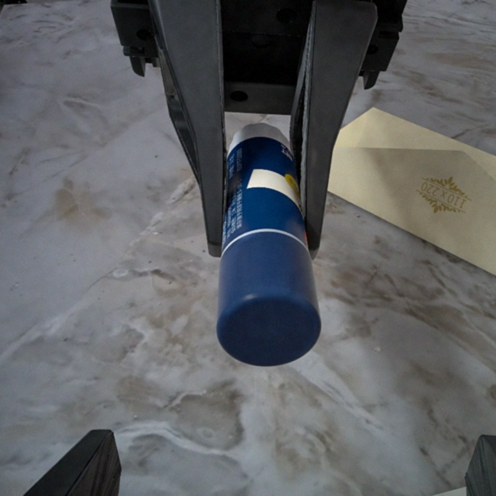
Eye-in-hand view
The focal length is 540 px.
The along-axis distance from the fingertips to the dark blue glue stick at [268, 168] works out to 4 inches.
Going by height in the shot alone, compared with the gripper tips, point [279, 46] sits higher.
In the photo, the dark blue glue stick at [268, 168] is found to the left of the gripper.
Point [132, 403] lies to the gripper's left.
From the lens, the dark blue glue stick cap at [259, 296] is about 5 inches away.
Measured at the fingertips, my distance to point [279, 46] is 6 inches.
